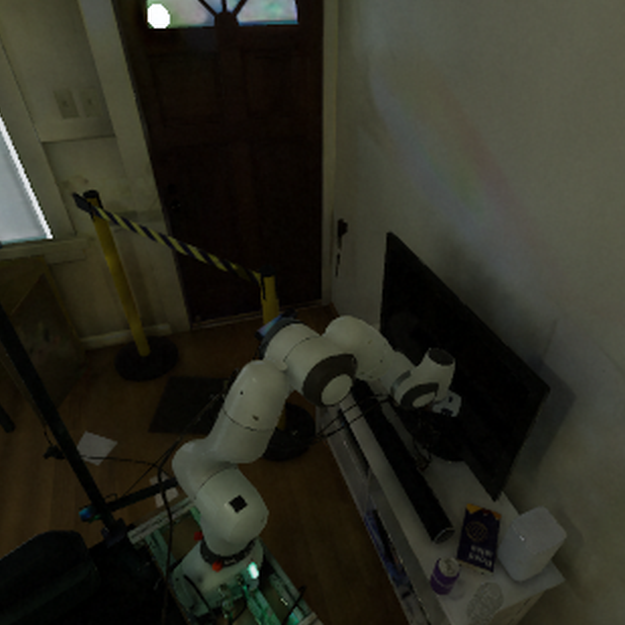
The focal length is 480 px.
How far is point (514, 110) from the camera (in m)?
1.223
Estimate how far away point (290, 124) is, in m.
2.419
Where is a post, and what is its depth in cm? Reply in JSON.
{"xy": [146, 356], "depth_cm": 279.7}
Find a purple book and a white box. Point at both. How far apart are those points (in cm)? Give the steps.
Purple book: at (472, 543), depth: about 139.2 cm
White box: at (518, 553), depth: about 126.9 cm
Difference in the image plane: about 9.1 cm
Depth difference = 139.2 - 126.9 = 12.3 cm
Distance = sqrt(difference in the image plane^2 + depth difference^2) = sqrt(9.1^2 + 12.3^2) = 15.3 cm
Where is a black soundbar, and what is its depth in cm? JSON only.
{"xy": [425, 510], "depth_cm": 142.3}
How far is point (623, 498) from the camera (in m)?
1.143
